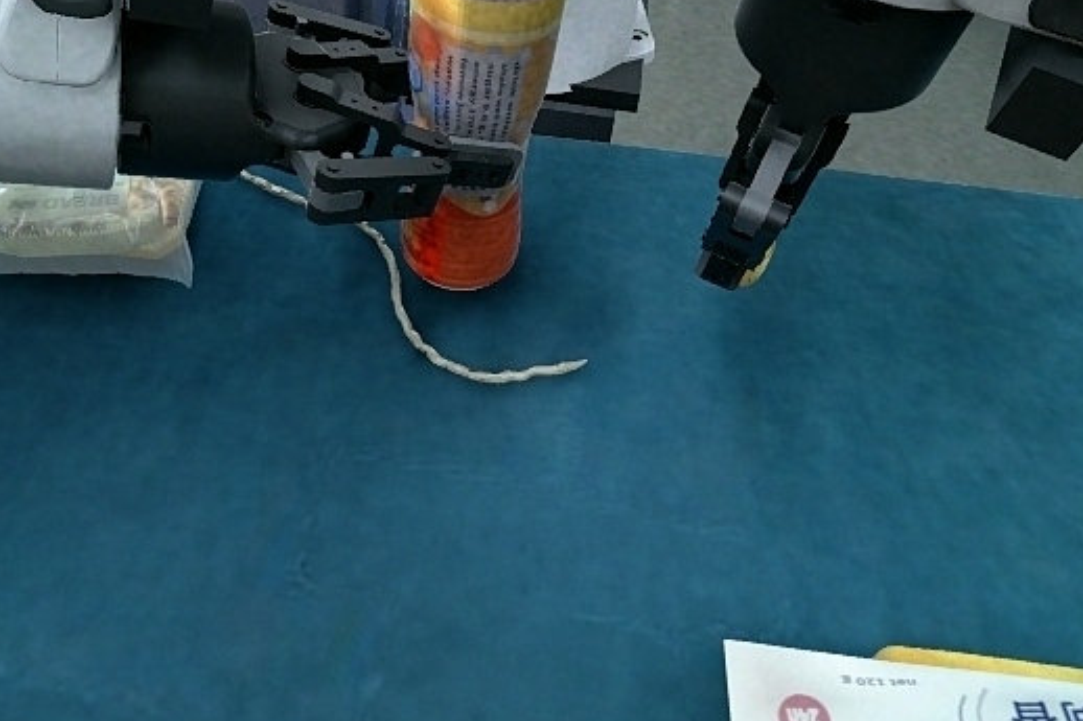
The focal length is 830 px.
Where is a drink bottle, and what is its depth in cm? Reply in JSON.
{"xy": [479, 13], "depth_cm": 33.0}
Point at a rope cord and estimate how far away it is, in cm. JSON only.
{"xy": [398, 308], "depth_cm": 45.6}
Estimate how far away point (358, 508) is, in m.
0.382
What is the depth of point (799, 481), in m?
0.407
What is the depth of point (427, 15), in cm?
34.2
